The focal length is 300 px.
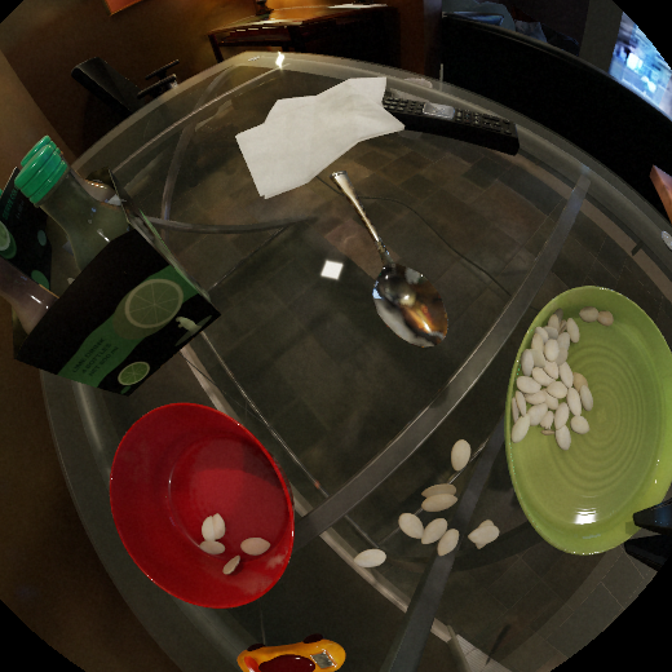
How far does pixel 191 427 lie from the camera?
165 mm

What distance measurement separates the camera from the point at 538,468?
0.144 m

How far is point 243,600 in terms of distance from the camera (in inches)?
3.99

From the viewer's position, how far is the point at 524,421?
153 millimetres

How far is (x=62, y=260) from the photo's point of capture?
125mm

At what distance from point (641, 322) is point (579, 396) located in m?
0.097

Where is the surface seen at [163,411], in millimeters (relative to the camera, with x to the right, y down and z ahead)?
(-96, 45, 144)

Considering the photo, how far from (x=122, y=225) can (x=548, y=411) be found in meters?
0.273

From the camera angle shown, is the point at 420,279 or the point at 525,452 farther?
the point at 420,279

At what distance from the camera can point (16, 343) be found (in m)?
0.100

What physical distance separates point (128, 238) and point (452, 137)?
0.322 m

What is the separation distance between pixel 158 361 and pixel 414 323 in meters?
0.188

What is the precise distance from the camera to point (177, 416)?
0.152 metres

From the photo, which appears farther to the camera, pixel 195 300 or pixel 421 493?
pixel 195 300

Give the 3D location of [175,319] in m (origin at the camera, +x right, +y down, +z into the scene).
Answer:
(-0.110, -0.010, 0.182)

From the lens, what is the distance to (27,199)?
0.099 metres

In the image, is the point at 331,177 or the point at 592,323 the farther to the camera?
the point at 331,177
